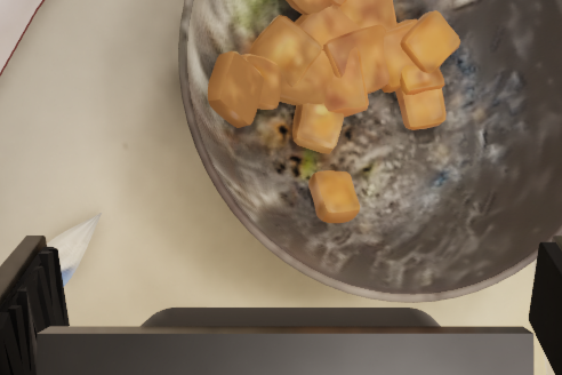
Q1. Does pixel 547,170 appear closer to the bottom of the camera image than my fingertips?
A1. No

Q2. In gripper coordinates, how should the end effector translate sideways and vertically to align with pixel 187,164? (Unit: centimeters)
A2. Left: 4.9 cm and down: 4.0 cm

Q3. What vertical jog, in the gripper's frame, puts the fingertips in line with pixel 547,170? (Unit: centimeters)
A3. Down: 3.8 cm

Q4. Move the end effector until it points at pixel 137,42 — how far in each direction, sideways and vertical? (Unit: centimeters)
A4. Left: 7.0 cm and up: 0.9 cm

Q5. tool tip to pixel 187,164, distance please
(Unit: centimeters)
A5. 17.1 cm

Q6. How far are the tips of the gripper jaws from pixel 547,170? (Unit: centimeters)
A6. 18.4 cm

